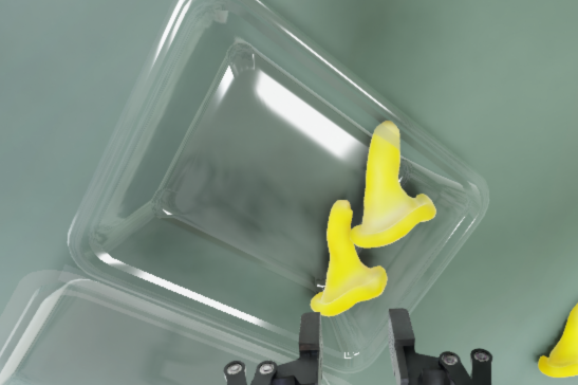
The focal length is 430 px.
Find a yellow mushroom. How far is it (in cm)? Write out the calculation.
Pixel: (380, 226)
Endpoints: (365, 190), (434, 205)
Apparent span = √((434 − 365)² + (205 − 190)²) = 71 px
Physical span ≈ 3.6 cm
Distance = focal length × physical span ÷ apparent span = 430 × 3.6 ÷ 71 = 21.8 cm
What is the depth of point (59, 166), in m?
0.193
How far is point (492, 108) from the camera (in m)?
0.233
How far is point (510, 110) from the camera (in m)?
0.236
